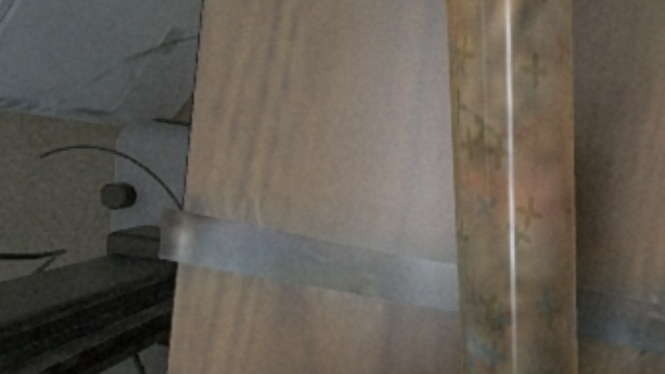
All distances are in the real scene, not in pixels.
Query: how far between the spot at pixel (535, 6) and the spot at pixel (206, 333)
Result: 139 millimeters
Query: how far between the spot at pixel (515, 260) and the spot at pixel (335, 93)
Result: 76 millimeters
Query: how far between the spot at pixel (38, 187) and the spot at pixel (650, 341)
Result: 1282 millimeters
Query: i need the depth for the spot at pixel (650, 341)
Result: 144 millimeters
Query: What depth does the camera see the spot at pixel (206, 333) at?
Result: 188 millimeters
